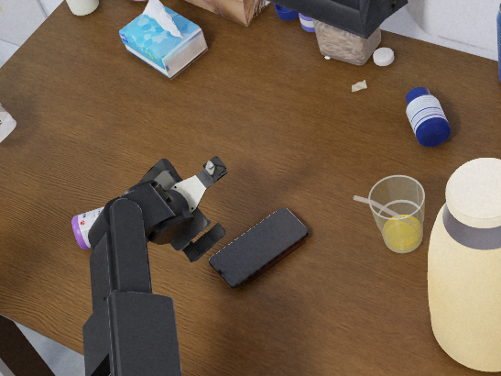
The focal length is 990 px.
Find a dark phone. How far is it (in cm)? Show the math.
Position in the image: (274, 237)
Opposite edges: (218, 276), (297, 219)
Apparent span = √((297 - 218)² + (276 - 219)²) = 97 px
True span ≈ 15.7 cm
Depth = focal length · true span / apparent span = 990 · 15.7 / 97 = 160.2 cm
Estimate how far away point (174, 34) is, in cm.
185.4
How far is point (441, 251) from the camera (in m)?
1.245
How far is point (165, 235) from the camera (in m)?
1.346
